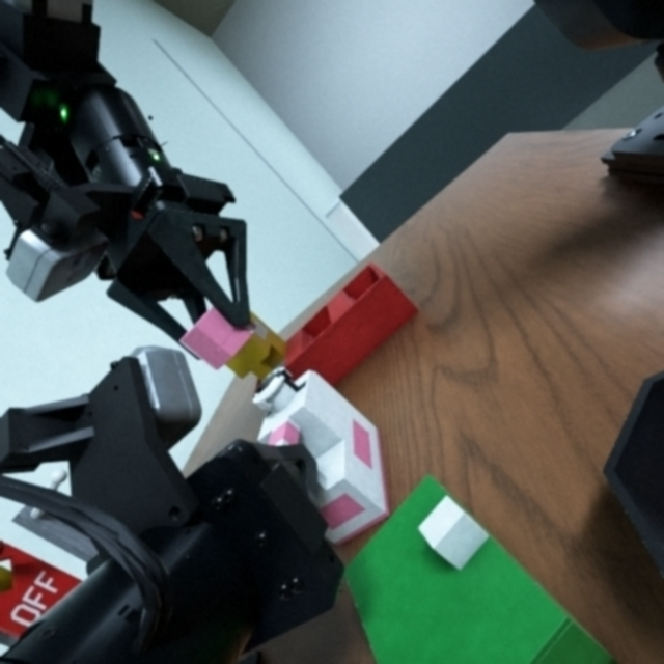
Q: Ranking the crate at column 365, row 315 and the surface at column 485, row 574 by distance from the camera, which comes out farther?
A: the crate at column 365, row 315
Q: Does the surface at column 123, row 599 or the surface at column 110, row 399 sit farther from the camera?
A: the surface at column 110, row 399
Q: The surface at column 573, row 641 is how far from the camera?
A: 4.5 inches
